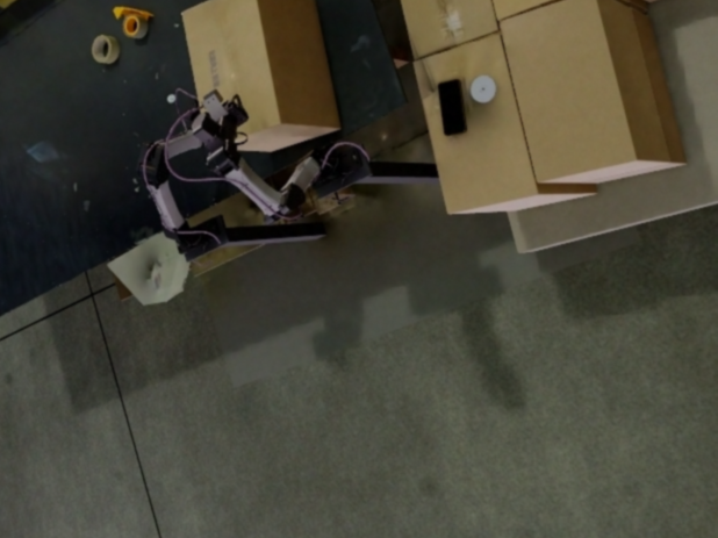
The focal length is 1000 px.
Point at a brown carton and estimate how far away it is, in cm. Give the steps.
Position in the image: (567, 50)
Opposite edges: (561, 1), (604, 176)
Span in the image = sqrt((604 - 561)^2 + (176 - 1)^2) = 180 px
Real span: about 51.5 cm
Depth = focal length * real span / span in the image = 1000 * 51.5 / 180 = 286.1 cm
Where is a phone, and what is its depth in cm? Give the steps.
Position in the image: (452, 126)
Opposite edges: (448, 80), (455, 134)
Span in the image = sqrt((455 - 448)^2 + (134 - 80)^2) = 54 px
Real span: about 16.8 cm
Depth = focal length * real span / span in the image = 1000 * 16.8 / 54 = 311.1 cm
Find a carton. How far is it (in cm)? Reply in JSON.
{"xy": [654, 74], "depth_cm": 306.5}
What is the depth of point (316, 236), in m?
4.08
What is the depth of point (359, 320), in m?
4.04
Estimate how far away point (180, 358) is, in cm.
461.4
